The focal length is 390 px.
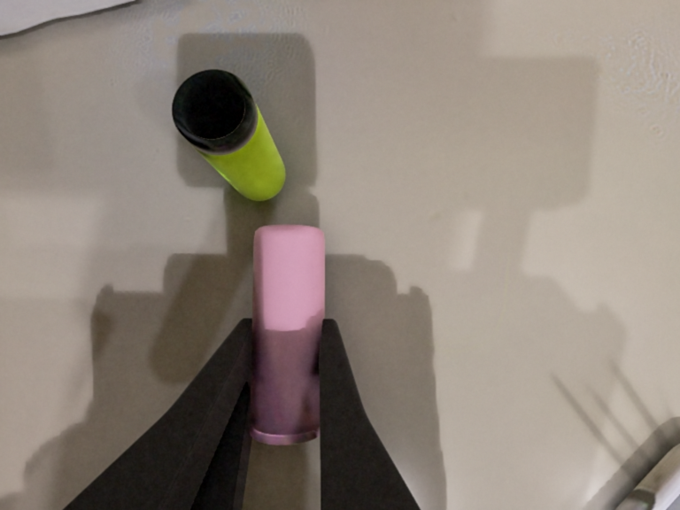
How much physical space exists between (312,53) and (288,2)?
2.1cm

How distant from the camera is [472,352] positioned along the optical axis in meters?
0.124

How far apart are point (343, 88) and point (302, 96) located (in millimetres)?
14

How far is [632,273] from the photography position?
0.415ft

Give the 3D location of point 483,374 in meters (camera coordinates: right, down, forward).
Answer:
(0.045, 0.038, 0.124)

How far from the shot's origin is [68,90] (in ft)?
0.441

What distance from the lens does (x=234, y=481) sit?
8.5 cm

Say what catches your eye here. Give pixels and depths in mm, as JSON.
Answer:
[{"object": "pink cylinder", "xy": [283, 287], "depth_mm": 91}, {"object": "lime green cylinder", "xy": [243, 138], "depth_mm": 84}]

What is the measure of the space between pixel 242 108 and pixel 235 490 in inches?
3.42

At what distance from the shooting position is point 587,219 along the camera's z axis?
0.128 meters

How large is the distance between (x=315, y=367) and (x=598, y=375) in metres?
0.092

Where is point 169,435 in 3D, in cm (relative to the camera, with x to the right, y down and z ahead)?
(-2.7, 2.9, 6.2)

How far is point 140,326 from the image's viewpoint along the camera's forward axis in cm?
12.6

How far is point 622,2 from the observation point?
0.446ft

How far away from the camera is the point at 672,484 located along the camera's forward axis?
109 mm
